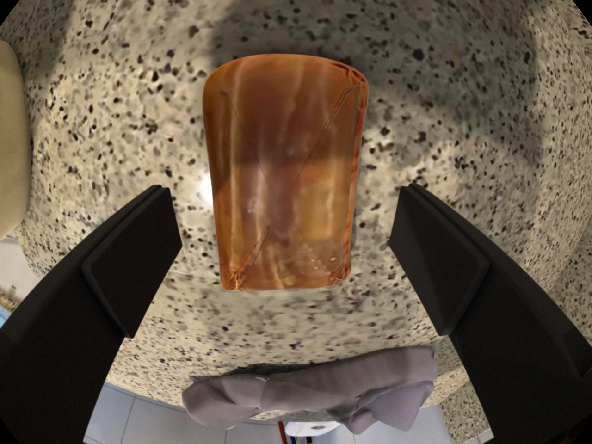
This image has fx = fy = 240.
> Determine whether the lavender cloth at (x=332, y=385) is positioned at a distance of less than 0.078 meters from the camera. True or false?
False
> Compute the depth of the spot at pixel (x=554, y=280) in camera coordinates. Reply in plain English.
From where the picture was taken, the spot at pixel (x=554, y=280) is about 0.179 meters away.
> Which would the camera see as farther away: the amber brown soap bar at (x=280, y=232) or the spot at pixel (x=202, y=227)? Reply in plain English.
Of the amber brown soap bar at (x=280, y=232) and the spot at pixel (x=202, y=227), the camera is farther from the spot at pixel (x=202, y=227).
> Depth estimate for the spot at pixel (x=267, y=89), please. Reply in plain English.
The range from the camera to the spot at pixel (x=267, y=89) is 0.072 meters.
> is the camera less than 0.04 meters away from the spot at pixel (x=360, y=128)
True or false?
False
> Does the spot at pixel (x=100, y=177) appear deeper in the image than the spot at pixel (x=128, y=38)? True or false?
True
